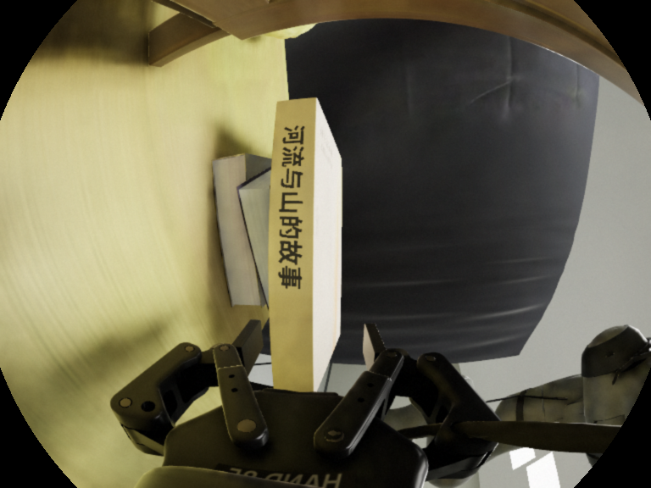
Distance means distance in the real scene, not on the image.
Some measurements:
* **the spot at <302, 230> to the spot at <84, 161> straight line:** 16.5 cm
* **distance camera to the spot at <221, 78>:** 20.7 cm
* **3D dist the spot at <243, 307> to the spot at <331, 161>:** 20.7 cm
* **measured depth of the spot at <331, 161>:** 25.6 cm
* **the spot at <302, 230> z-depth:** 18.5 cm
* **the spot at <243, 307> depth:** 28.4 cm
* **estimated depth of the spot at <84, 161>:** 8.4 cm
* **depth reading for the spot at <276, 9>:** 7.6 cm
